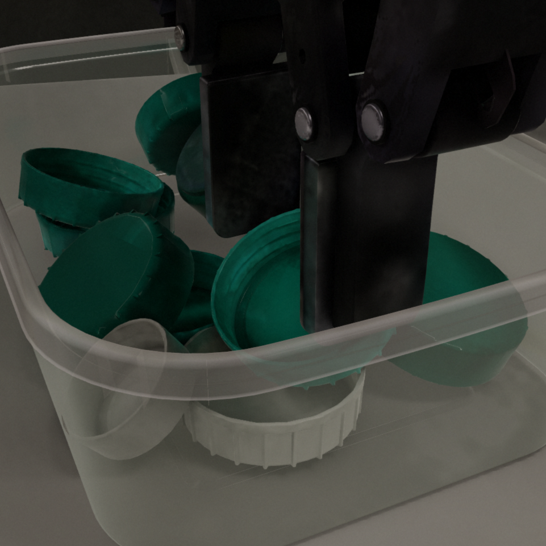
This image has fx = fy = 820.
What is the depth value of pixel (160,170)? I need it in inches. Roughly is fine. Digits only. 11
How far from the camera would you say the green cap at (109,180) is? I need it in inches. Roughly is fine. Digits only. 10
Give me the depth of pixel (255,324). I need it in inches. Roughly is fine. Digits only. 7
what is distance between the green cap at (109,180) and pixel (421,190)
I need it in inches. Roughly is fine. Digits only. 6
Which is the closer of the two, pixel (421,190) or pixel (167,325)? pixel (421,190)
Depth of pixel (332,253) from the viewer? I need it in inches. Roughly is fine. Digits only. 6
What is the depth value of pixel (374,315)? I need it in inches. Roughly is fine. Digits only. 6
